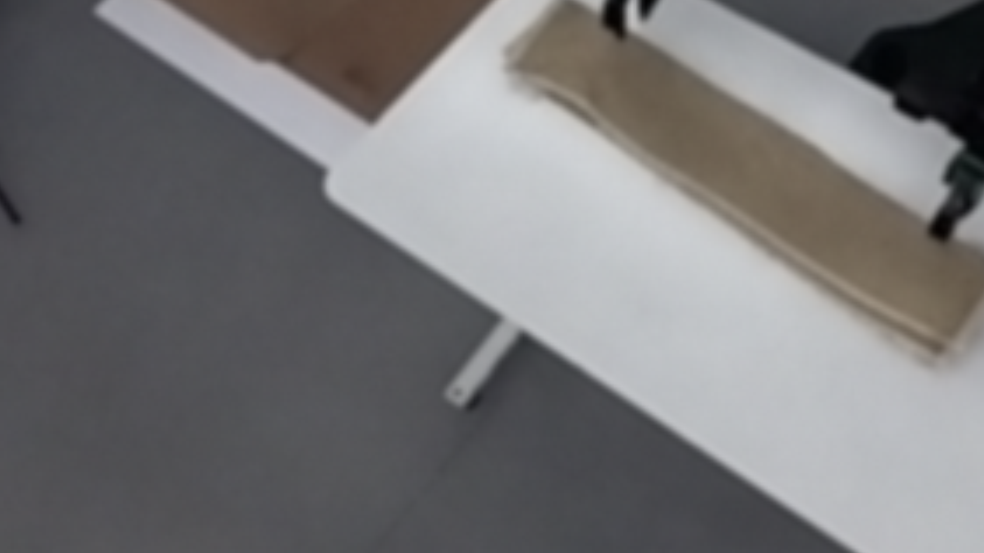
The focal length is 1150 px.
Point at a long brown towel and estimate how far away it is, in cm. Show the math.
Location: (726, 169)
Opposite edges: (525, 30), (980, 324)
Size in the image = sqrt((980 - 525)^2 + (324 - 30)^2) = 542 px
Actual size ≈ 77.9 cm
Distance from the camera = focal length * actual size / size in the image = 1150 * 77.9 / 542 = 165.3 cm
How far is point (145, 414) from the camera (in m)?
2.376
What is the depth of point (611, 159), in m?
1.647
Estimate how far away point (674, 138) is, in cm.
164.2
